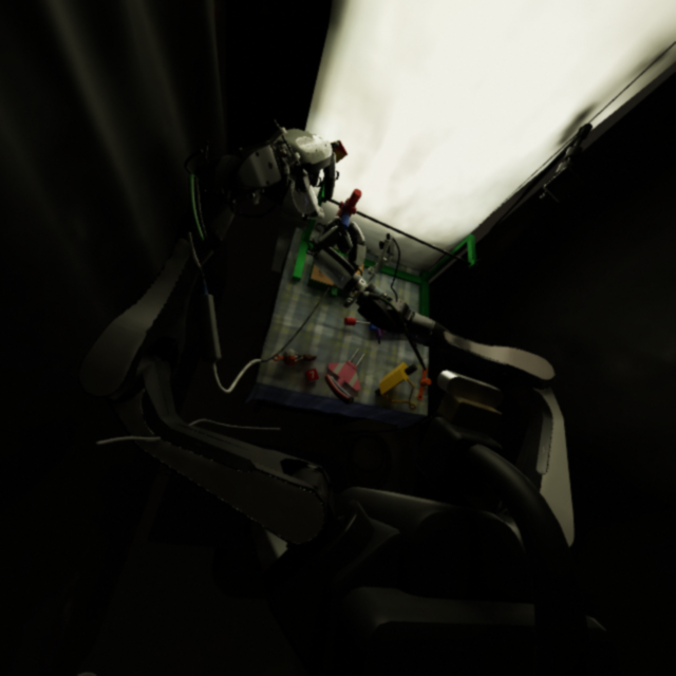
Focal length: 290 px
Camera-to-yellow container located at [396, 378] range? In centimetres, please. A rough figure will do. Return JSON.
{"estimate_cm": 76}
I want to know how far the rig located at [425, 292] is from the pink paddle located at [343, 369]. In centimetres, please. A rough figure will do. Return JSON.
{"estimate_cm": 41}
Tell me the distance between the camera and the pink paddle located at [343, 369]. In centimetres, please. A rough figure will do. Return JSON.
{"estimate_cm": 81}
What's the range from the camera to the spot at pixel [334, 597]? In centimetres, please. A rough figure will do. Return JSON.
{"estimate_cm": 28}
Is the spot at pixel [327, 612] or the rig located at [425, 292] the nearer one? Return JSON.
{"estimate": "spot at pixel [327, 612]"}
